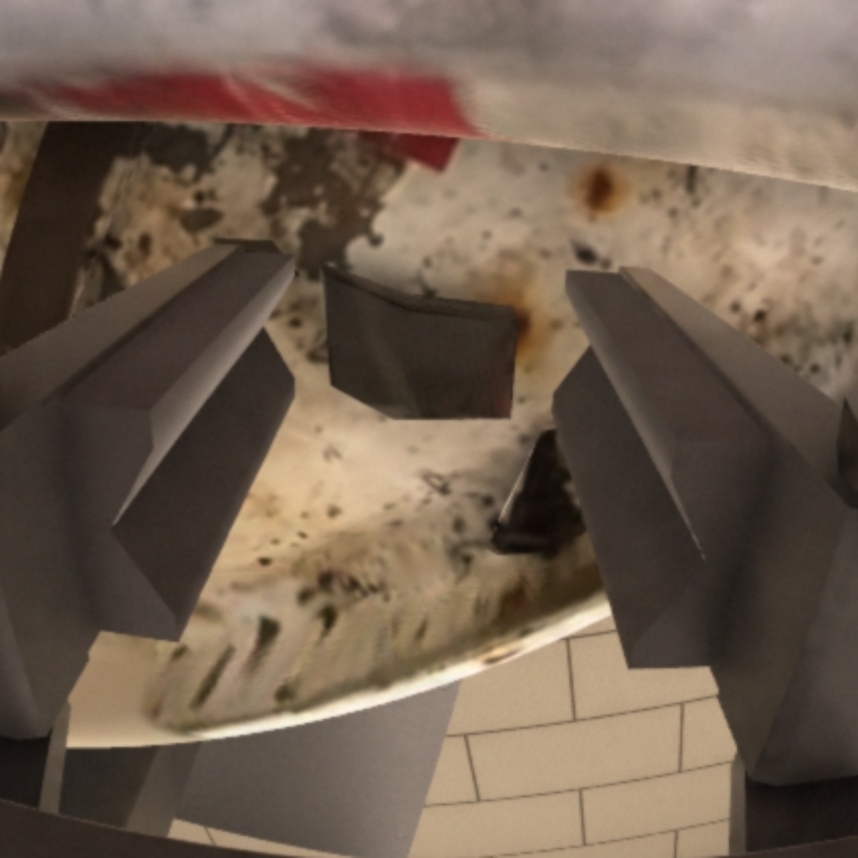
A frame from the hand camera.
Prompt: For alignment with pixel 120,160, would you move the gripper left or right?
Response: Left

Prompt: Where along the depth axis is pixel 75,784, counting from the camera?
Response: 356 millimeters

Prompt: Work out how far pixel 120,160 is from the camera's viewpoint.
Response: 107 millimeters

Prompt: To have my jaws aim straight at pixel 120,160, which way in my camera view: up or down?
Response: Up

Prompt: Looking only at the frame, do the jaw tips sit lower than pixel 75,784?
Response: No

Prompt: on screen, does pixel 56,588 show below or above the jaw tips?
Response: Below

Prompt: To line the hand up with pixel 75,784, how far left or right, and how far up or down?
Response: Left 208 millimeters, then down 312 millimeters

